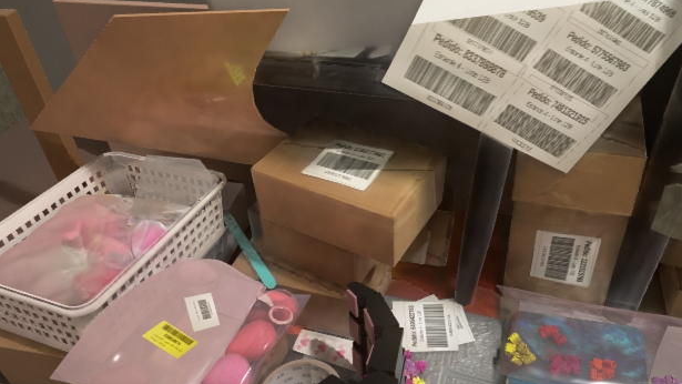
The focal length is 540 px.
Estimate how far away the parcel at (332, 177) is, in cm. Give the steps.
Physical span ~ 18.7 cm
Edges: (269, 153), (432, 215)
Span in pixels = sqrt((432 - 269)**2 + (215 - 153)**2) = 174 px
Depth = focal length * physical span / span in pixels = 540 * 18.7 / 174 = 58.0 cm
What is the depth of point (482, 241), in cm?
60.3
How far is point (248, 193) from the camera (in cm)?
88.6
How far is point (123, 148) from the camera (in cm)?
93.7
